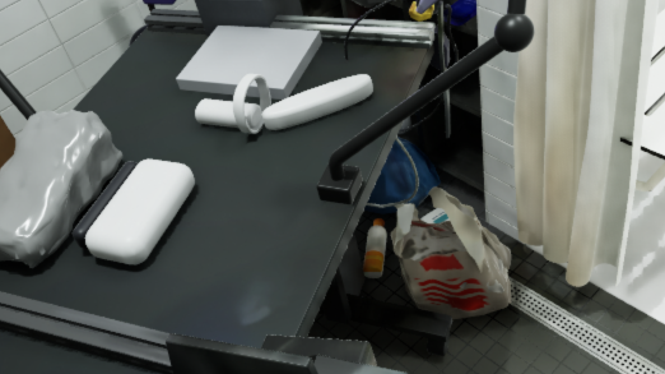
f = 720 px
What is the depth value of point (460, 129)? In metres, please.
approx. 2.295 metres

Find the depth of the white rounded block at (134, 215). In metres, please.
approx. 0.991 metres

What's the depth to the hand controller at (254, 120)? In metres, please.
approx. 1.148 metres

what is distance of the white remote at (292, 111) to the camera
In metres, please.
approx. 1.123 metres

